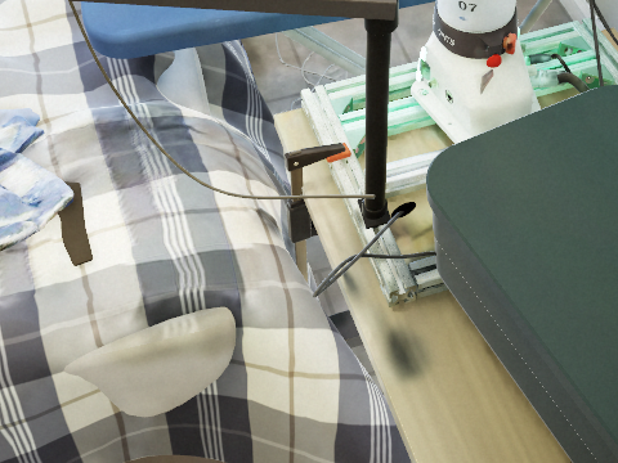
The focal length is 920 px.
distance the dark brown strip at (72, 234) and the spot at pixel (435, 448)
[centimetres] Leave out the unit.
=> 67
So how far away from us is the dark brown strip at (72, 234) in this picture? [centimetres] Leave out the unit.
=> 146
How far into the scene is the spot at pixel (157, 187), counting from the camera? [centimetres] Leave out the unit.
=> 152
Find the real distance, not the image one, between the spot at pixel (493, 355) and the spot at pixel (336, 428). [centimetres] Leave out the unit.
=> 35
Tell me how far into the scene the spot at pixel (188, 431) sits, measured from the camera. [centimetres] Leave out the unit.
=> 159
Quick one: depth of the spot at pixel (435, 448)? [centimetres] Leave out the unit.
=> 114
